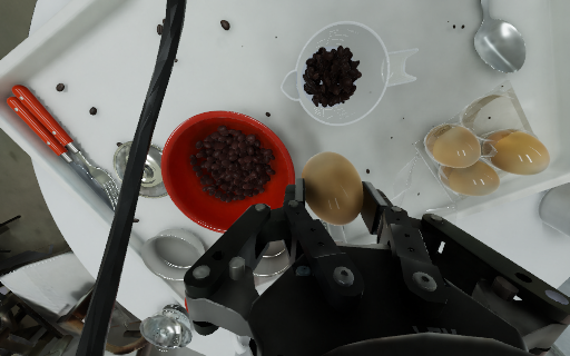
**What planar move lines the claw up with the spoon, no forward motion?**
Move 188 mm to the right and 120 mm up to align with the spoon.

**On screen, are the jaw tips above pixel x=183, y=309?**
Yes.

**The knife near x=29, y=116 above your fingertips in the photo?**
Yes.

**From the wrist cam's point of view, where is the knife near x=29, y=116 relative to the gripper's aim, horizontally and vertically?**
379 mm to the left and 35 mm up in the gripper's frame.

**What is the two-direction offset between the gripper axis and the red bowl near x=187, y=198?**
To line the gripper up with the red bowl near x=187, y=198 in its own frame, it should move 170 mm to the left and 67 mm down.

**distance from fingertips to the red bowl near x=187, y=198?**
209 mm in a straight line.

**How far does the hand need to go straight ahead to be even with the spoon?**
Something like 142 mm.

